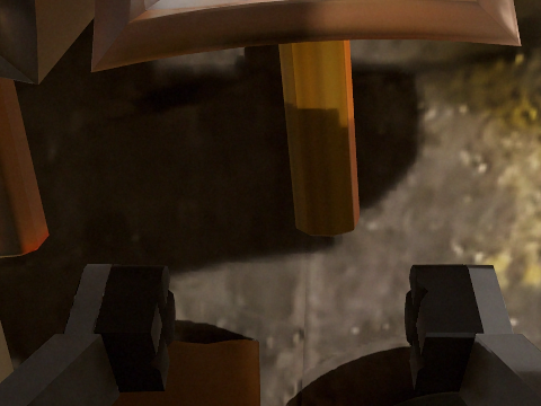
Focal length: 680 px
sensor-to-pixel (304, 77) distance: 20.4 centimeters
depth order pixel (457, 12) vs pixel (309, 164) - farther: pixel (309, 164)
pixel (244, 16) distance from viewpoint: 15.4 centimeters
lens-to-pixel (435, 312) distance: 11.5 centimeters
pixel (34, 14) z distance from camera: 15.6 centimeters
